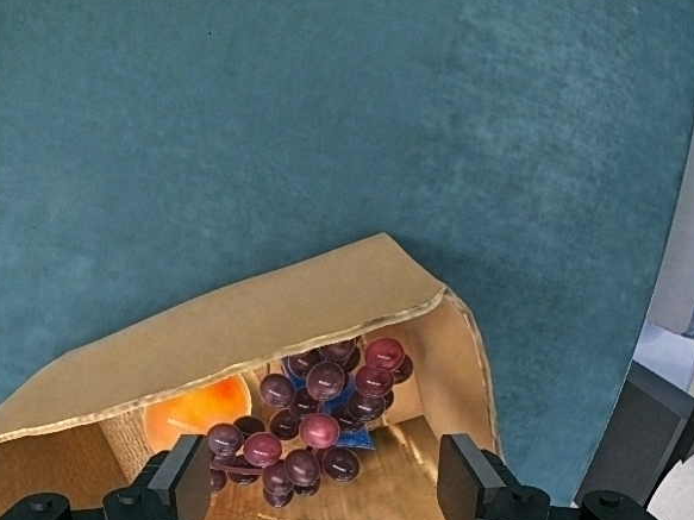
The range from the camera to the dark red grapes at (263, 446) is 26.5 cm.
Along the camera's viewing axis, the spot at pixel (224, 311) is 27.7 cm out.
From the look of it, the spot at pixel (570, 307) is 37.7 cm from the camera.
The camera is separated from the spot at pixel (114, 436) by 34.7 cm.
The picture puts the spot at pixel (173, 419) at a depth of 29.3 cm.
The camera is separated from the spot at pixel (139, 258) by 33.5 cm.
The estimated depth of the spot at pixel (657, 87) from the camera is 35.8 cm.
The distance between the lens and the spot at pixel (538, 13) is 33.9 cm.
